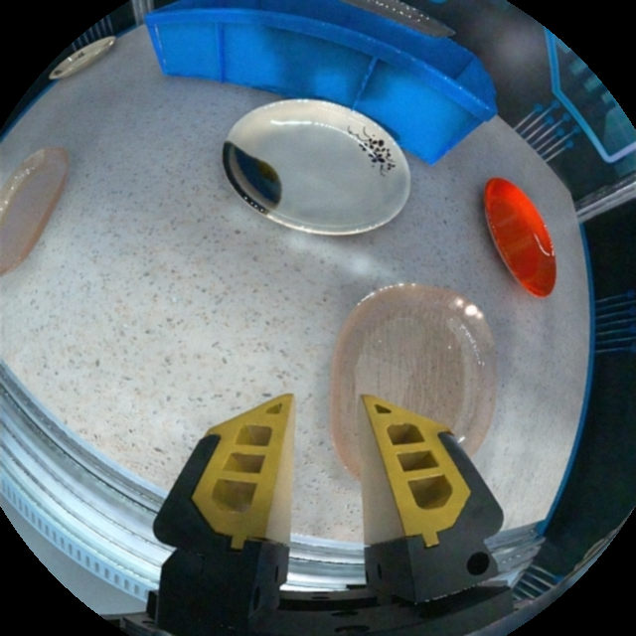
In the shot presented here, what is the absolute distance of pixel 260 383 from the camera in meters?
0.152

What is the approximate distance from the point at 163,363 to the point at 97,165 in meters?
0.203

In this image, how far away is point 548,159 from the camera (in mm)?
322

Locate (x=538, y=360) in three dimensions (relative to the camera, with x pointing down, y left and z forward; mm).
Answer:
(49, -254, 213)

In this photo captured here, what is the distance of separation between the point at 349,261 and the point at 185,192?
0.446 ft

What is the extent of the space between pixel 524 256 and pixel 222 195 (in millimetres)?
319

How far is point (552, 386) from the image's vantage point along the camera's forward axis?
0.217 m

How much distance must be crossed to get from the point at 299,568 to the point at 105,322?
24.4cm

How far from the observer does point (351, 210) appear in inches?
6.99

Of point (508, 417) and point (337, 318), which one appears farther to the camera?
point (508, 417)

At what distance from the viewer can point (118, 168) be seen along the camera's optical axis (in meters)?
0.148

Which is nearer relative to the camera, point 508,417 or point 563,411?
point 508,417

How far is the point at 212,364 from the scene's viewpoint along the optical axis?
0.483 feet

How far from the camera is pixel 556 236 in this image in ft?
0.893

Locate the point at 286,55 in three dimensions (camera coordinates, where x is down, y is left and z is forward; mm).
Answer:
(-237, 28, 140)

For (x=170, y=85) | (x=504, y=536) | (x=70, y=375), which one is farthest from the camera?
(x=504, y=536)

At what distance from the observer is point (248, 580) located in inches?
1.06
